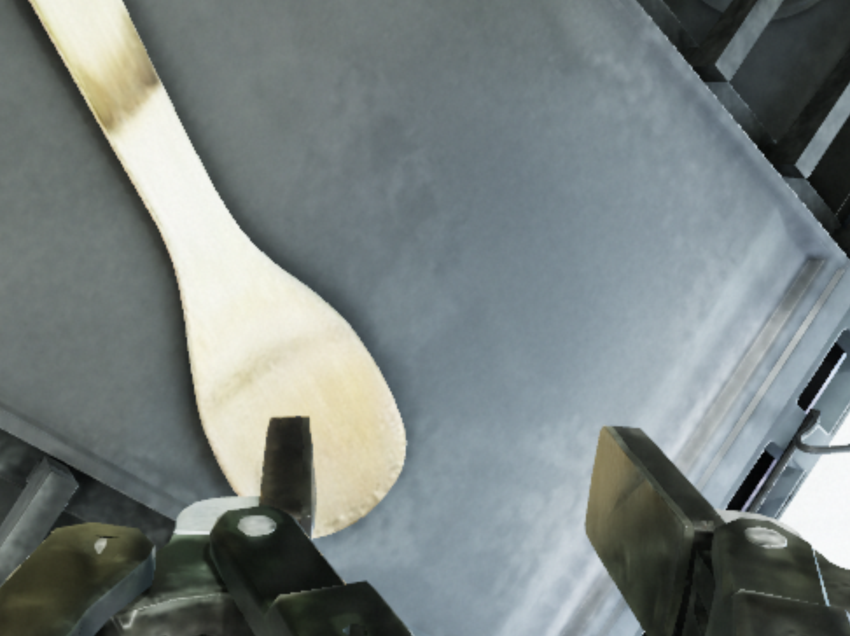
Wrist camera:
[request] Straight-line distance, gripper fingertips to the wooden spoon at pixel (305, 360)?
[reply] 13.6 cm.
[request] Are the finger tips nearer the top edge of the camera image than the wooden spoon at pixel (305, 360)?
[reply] No.
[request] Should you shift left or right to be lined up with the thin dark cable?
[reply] Right.
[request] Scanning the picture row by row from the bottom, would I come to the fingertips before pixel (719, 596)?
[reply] No.
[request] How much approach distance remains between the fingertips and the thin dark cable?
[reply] 18.8 cm.
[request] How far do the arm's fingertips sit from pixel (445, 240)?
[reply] 16.3 cm.
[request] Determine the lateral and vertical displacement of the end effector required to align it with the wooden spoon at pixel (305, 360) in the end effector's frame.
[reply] 2.3 cm left, 2.5 cm down.
